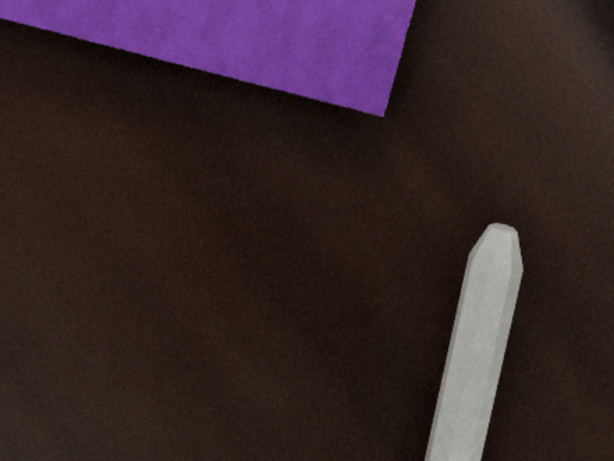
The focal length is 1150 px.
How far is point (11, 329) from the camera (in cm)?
23.7
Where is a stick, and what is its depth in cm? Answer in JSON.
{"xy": [487, 295], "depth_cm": 21.9}
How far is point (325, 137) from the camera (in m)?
0.24
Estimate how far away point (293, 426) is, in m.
0.24
